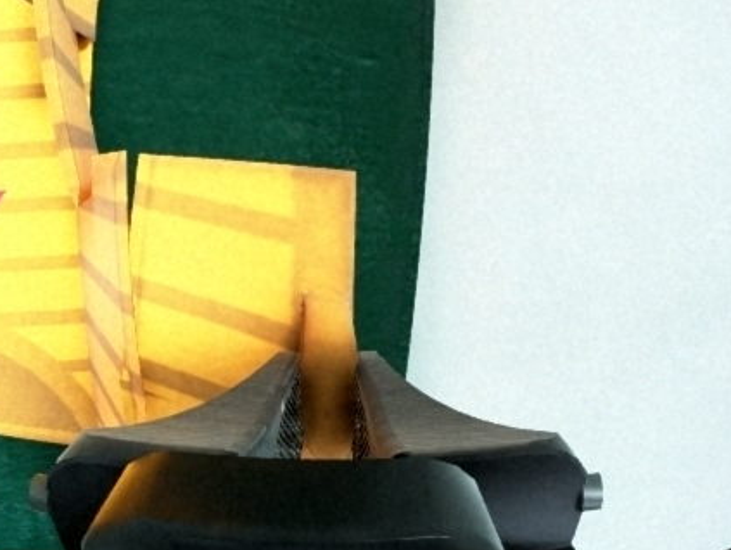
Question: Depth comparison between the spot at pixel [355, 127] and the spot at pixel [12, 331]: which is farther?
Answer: The spot at pixel [355, 127] is more distant.

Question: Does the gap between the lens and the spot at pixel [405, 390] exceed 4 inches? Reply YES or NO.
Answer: NO

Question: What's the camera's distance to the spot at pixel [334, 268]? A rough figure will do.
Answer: Around 4 inches.

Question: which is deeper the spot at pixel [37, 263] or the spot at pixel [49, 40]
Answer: The spot at pixel [37, 263] is the farther one.

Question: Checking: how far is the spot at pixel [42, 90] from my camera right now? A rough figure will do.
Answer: Roughly 6 inches.

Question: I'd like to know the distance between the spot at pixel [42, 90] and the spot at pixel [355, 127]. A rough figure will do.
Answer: Around 6 inches, point to point.

